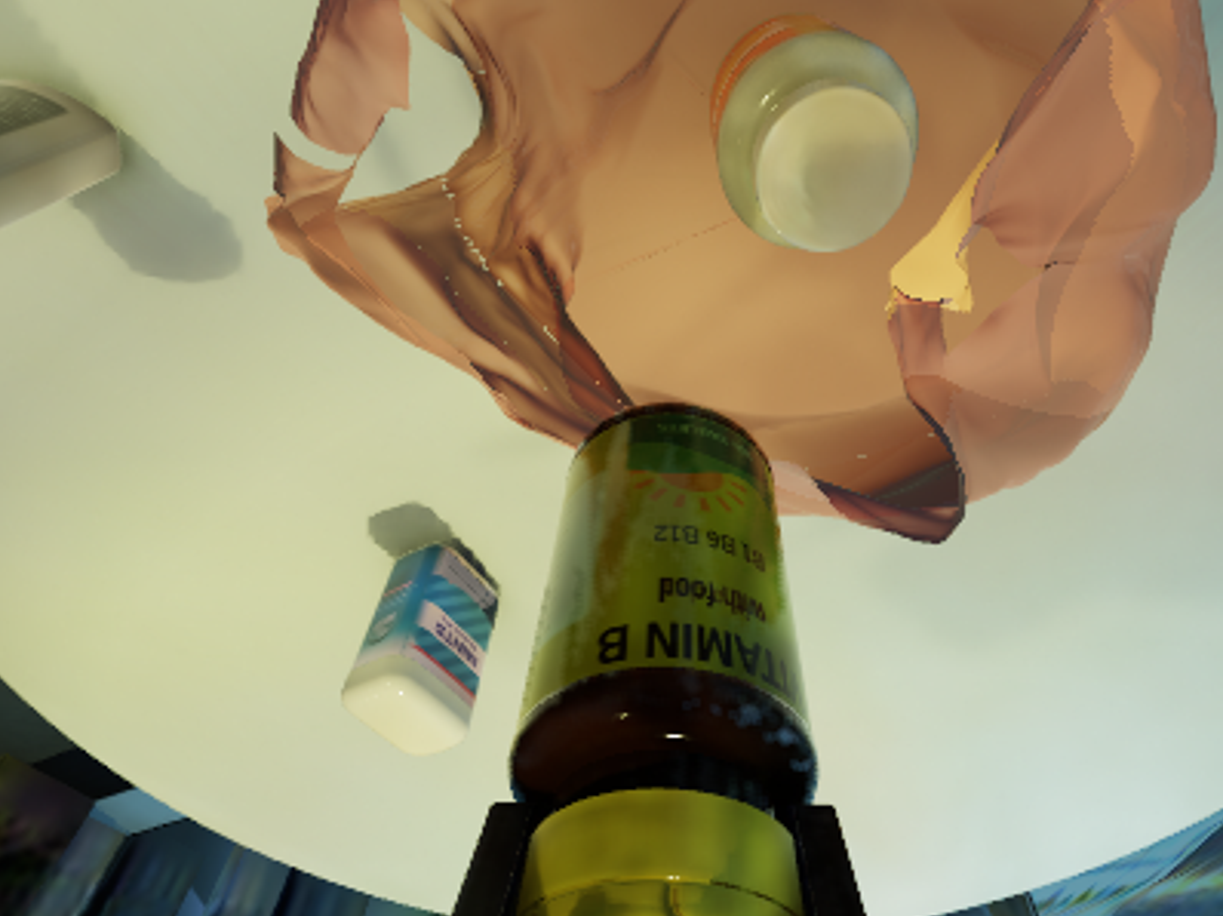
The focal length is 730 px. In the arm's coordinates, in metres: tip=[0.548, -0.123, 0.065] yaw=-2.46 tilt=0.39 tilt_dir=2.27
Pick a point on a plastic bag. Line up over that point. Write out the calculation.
Plastic bag: pixel (619, 78)
Spot straight below the gripper: (663, 660)
Error right in the image ≈ -0.015 m
Error up in the image ≈ 0.071 m
Image right, in the arm's axes = (cos(yaw), sin(yaw)) = (cos(-2.46), sin(-2.46)) = (-0.777, -0.630)
Image up, in the arm's axes = (-sin(yaw), cos(yaw)) = (0.630, -0.777)
Move = error right * image right + error up * image up = -0.015 * (-0.777, -0.630) + 0.071 * (0.630, -0.777) = (0.056, -0.046) m
Goal = tip + move = (0.548, -0.123) + (0.056, -0.046) = (0.604, -0.169) m
Distance to move = sqrt(0.056^2 + (-0.046)^2) = 0.072 m
Lined up to begin with (within 0.02 m)? 0.072 >= 0.02, so no
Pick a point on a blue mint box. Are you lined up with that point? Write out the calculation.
Blue mint box: pixel (416, 637)
Spot straight below the gripper: (663, 660)
Error right in the image ≈ -0.117 m
Error up in the image ≈ -0.150 m, after correcting for the viewing angle (in raw pixels, the point is above the landing spot)
Image right, in the arm's axes = (cos(yaw), sin(yaw)) = (cos(-2.46), sin(-2.46)) = (-0.777, -0.630)
Image up, in the arm's axes = (-sin(yaw), cos(yaw)) = (0.630, -0.777)
Move = error right * image right + error up * image up = -0.117 * (-0.777, -0.630) + (-0.150) * (0.630, -0.777) = (-0.004, 0.190) m
Goal = tip + move = (0.548, -0.123) + (-0.004, 0.190) = (0.544, 0.067) m
Distance to move = sqrt((-0.004)^2 + 0.190^2) = 0.190 m
Lined up (within 0.02 m)? 0.190 >= 0.02, so no
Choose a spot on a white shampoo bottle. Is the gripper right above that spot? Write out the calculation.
White shampoo bottle: pixel (26, 139)
Spot straight below the gripper: (663, 660)
Error right in the image ≈ -0.202 m
Error up in the image ≈ 0.057 m
Image right, in the arm's axes = (cos(yaw), sin(yaw)) = (cos(-2.46), sin(-2.46)) = (-0.777, -0.630)
Image up, in the arm's axes = (-sin(yaw), cos(yaw)) = (0.630, -0.777)
Move = error right * image right + error up * image up = -0.202 * (-0.777, -0.630) + 0.057 * (0.630, -0.777) = (0.193, 0.083) m
Goal = tip + move = (0.548, -0.123) + (0.193, 0.083) = (0.741, -0.040) m
Distance to move = sqrt(0.193^2 + 0.083^2) = 0.210 m
Lined up (within 0.02 m)? 0.210 >= 0.02, so no
